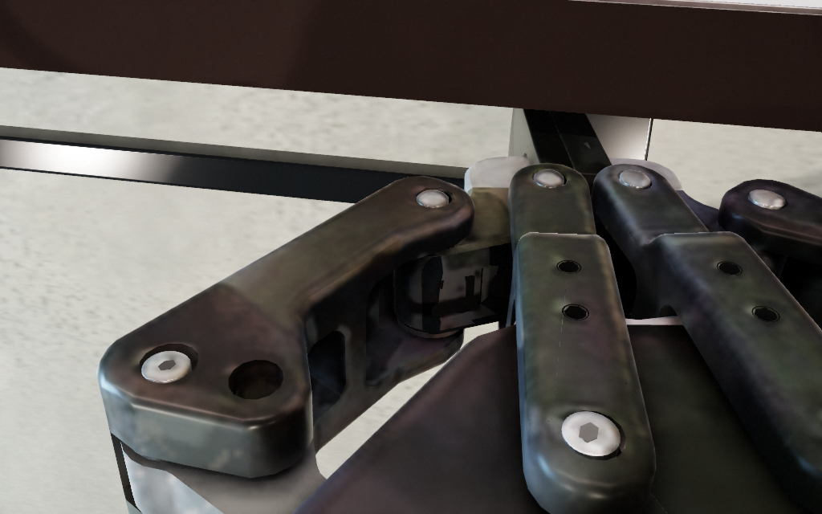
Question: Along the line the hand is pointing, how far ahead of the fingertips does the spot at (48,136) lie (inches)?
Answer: 2.3 inches.

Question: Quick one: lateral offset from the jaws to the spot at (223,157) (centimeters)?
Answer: 7.4 centimeters to the left.

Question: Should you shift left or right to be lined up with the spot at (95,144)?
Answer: Left.

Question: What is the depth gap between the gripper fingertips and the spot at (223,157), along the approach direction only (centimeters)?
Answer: 4.6 centimeters.

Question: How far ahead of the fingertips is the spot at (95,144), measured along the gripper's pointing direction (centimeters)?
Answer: 5.3 centimeters.

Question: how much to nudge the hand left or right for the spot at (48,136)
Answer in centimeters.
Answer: 12.4 centimeters to the left.

